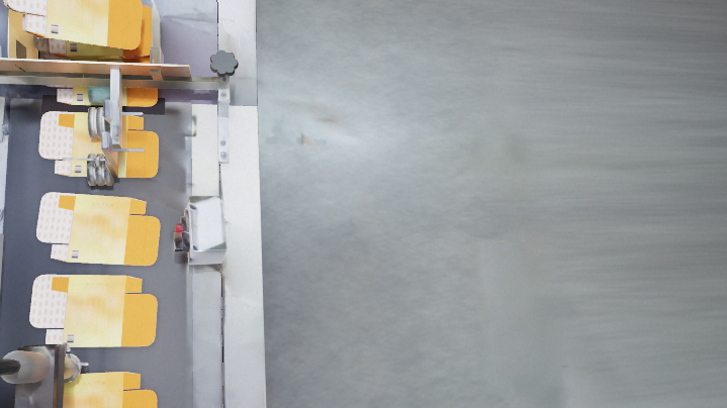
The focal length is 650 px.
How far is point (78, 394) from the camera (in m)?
1.07
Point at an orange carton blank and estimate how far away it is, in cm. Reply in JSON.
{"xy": [72, 309], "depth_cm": 109.6}
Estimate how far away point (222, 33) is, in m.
1.25
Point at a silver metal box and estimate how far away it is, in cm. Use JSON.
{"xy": [195, 219], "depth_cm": 107.9}
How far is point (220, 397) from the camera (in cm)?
112.0
